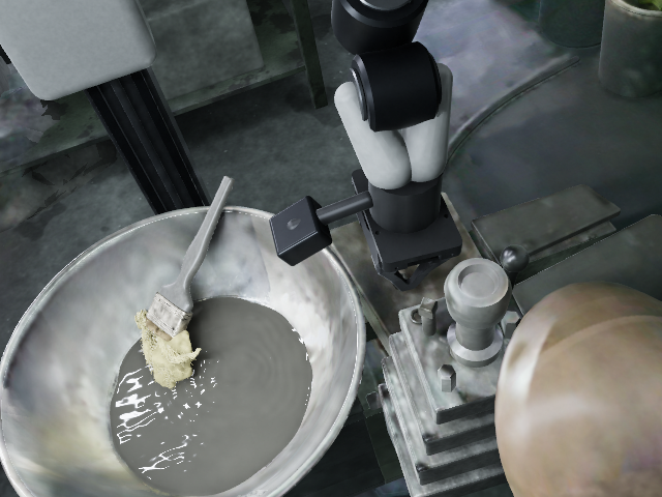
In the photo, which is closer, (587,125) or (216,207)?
(216,207)

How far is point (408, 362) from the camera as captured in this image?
45.1 cm

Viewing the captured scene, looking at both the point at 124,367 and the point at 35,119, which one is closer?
the point at 124,367

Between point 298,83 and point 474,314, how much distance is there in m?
1.995

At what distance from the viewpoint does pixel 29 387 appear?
0.562 m

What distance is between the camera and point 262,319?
64.9 centimetres

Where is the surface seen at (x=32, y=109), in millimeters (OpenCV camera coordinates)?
(-928, -432, 2028)

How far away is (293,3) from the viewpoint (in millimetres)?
1834

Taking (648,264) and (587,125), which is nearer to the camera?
(648,264)

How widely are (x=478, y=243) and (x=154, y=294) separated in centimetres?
34.1

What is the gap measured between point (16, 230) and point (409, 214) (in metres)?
1.858

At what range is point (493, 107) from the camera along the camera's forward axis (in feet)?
6.588

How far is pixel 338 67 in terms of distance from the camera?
2260mm

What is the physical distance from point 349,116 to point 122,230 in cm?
28.5

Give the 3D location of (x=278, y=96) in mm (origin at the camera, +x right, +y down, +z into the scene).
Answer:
(-178, -515, 2218)

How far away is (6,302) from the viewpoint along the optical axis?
187.0 cm

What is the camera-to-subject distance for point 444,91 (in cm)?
46.3
